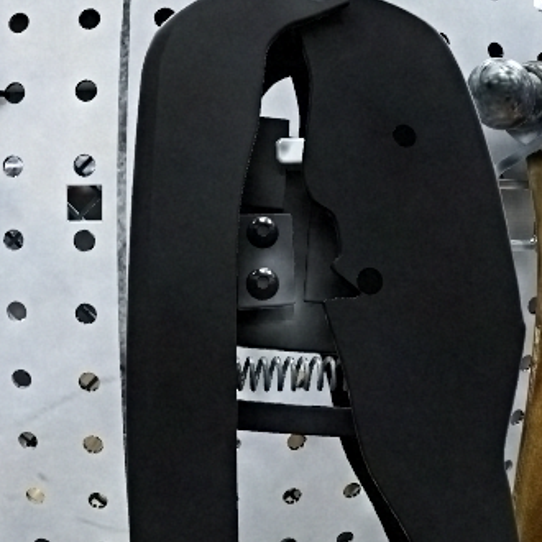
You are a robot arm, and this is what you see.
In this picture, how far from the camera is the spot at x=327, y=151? 7.5 cm
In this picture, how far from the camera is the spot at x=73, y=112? 16.2 cm
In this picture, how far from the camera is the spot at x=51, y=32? 15.6 cm
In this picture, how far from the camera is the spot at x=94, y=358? 17.7 cm
